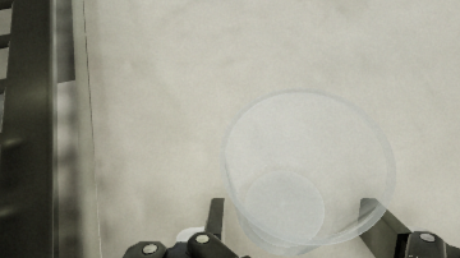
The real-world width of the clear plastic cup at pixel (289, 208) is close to 6.9 cm.
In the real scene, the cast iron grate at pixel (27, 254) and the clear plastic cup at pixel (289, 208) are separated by 12.7 cm, point to point.
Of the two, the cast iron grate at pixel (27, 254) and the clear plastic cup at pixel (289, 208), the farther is the clear plastic cup.
